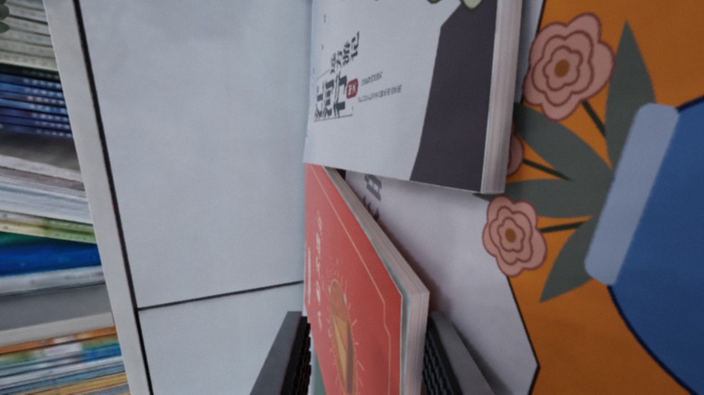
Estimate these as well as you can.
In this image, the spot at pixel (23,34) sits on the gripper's left.
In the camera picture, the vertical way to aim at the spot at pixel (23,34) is up.
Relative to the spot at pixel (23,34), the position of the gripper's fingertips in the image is lower.
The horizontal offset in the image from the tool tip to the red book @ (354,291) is 3 mm to the left.
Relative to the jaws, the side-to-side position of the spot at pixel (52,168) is 279 mm to the left.
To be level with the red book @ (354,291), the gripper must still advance 46 mm.
